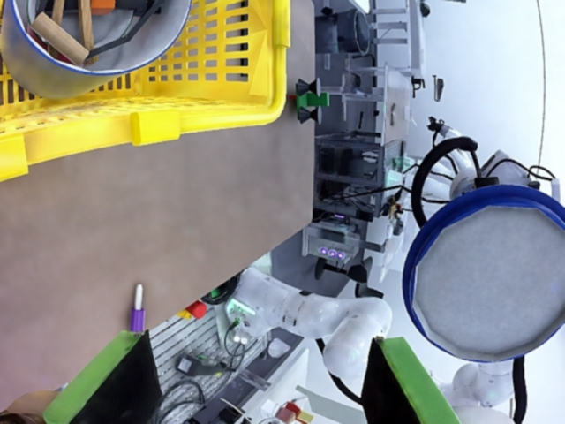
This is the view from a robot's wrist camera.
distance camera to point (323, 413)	33.0 in
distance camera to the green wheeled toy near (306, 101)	24.3 in
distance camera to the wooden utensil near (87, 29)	5.9 in
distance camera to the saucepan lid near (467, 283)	7.1 in
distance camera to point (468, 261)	7.0 in
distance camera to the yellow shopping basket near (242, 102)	9.4 in
